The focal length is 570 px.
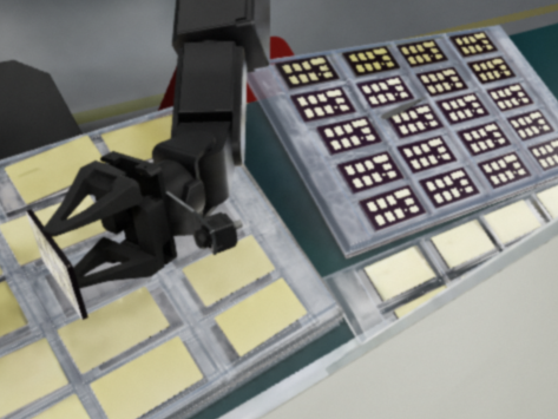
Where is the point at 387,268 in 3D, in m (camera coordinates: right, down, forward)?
(0.154, 0.084, 0.801)

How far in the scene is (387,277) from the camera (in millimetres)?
793

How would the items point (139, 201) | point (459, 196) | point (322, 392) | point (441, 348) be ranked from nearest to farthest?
point (322, 392) < point (441, 348) < point (139, 201) < point (459, 196)

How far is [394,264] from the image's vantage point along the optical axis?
808mm

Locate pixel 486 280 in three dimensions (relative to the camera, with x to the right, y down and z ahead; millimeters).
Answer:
(89, 30, 241)

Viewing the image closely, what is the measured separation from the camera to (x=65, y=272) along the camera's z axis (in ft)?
1.416

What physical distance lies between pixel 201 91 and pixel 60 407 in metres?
0.362

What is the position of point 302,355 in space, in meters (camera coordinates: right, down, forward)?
(0.030, 0.186, 0.716)

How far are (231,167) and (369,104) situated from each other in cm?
39.7

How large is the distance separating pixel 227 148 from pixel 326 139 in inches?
12.17

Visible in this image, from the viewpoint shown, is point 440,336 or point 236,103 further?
point 236,103

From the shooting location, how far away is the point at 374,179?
872mm

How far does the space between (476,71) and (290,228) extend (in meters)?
0.543

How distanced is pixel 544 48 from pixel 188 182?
1030mm

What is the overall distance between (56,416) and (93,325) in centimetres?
9.7

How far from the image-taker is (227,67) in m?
0.663

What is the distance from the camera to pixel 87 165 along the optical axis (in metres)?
0.512

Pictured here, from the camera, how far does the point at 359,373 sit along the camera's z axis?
0.658 ft

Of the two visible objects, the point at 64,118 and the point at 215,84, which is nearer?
the point at 215,84

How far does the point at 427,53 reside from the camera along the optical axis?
3.528 ft

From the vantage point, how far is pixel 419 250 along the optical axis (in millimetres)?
836

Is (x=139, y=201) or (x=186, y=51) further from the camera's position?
(x=186, y=51)

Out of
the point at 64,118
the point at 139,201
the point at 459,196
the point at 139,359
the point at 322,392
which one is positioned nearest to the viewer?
the point at 322,392
